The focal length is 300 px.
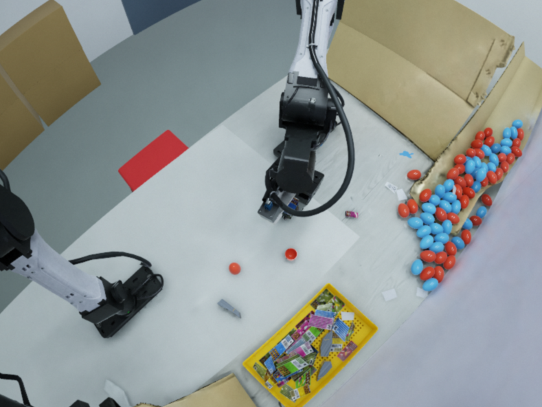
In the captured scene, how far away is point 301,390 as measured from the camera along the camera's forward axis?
20.31 inches

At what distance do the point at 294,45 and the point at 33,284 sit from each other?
2306 millimetres

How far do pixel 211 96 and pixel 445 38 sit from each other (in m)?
1.61

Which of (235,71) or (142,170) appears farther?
(235,71)

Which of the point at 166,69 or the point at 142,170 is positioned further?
the point at 166,69

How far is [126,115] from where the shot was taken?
1.87 m

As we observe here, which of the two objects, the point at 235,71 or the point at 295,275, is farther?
the point at 235,71

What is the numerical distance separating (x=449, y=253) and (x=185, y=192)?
2.227ft

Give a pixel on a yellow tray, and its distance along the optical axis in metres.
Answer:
(367,328), 0.568 metres

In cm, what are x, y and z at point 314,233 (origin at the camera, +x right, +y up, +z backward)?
(10.2, -7.0, -67.9)

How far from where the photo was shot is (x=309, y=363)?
0.54 m

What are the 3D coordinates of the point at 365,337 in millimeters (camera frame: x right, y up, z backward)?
(195, -285, -559)

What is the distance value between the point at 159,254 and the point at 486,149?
91.6 cm

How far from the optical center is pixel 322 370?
514 mm

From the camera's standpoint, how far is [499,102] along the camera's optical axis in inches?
28.01

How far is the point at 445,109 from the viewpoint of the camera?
676 mm

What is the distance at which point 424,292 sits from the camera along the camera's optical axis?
0.60 meters

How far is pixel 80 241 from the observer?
2.239 feet
